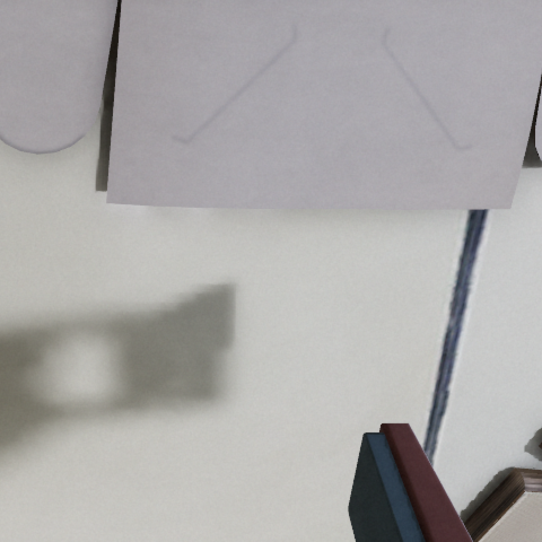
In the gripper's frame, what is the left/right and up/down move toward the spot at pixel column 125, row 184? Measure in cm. left 0.3, up 3.2
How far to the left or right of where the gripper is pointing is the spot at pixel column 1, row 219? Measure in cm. left 3.6
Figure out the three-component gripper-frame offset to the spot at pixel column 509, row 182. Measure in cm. right 8.5, up 2.9, forward 4.3
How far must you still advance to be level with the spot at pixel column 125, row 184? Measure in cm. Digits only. 3.5
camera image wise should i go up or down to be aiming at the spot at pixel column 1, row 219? up
